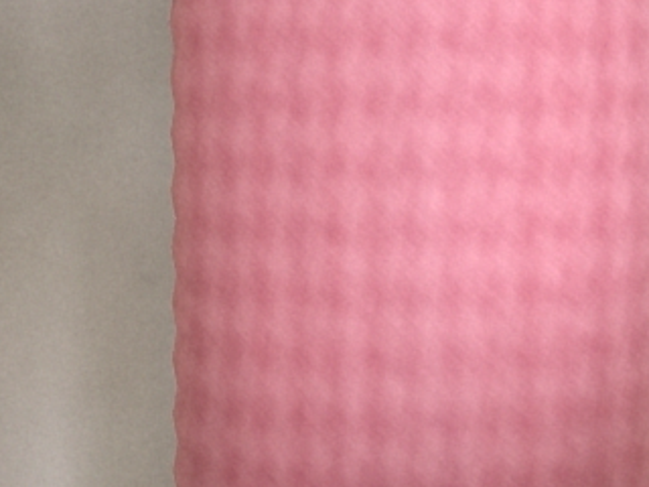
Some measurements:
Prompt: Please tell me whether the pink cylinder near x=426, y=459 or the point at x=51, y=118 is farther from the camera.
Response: The point at x=51, y=118

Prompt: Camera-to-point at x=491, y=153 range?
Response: 73 millimeters

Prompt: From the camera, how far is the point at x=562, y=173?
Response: 75 millimeters

